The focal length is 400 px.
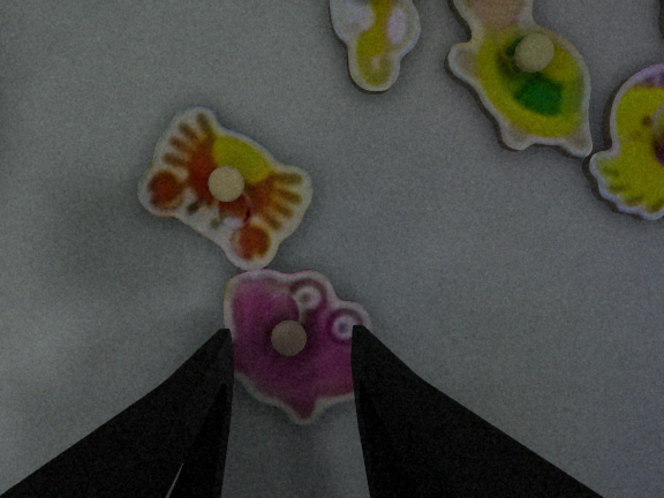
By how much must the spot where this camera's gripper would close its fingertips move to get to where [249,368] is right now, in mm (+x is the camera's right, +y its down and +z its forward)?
(-19, 17, 31)

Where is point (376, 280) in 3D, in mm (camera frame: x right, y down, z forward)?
(16, 12, 153)

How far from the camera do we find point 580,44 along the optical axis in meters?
0.157

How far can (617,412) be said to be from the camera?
164 mm

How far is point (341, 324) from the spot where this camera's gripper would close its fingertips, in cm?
3.7

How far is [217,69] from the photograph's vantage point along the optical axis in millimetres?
143

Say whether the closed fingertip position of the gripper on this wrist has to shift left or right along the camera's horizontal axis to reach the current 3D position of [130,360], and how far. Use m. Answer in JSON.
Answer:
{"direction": "left", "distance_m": 0.064}

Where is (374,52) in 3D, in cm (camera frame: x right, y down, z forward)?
(1.4, -7.0, 14.5)

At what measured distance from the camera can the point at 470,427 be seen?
0.206 feet

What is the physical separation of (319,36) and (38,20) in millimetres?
102

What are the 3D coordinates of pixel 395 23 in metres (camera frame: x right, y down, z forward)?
(0.022, -0.080, 0.145)

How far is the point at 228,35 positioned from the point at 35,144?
8.1 cm

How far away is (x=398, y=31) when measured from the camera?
0.478ft

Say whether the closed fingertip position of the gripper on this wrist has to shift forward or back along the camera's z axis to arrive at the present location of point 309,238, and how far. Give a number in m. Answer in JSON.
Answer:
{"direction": "forward", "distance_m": 0.036}

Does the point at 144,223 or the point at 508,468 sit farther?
the point at 144,223

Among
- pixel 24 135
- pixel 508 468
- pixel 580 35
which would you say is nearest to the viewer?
pixel 508 468

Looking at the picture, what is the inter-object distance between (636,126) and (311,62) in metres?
0.119

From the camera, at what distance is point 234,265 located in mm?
147

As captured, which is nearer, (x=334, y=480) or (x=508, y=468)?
(x=508, y=468)

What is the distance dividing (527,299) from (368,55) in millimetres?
107

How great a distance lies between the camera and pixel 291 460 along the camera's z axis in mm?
152

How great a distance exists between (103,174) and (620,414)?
0.703 feet

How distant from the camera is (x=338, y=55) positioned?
5.81 inches

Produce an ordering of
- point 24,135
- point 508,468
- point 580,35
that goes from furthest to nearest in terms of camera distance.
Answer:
point 580,35, point 24,135, point 508,468

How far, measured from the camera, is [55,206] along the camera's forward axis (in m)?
0.139

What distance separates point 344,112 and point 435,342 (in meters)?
0.092
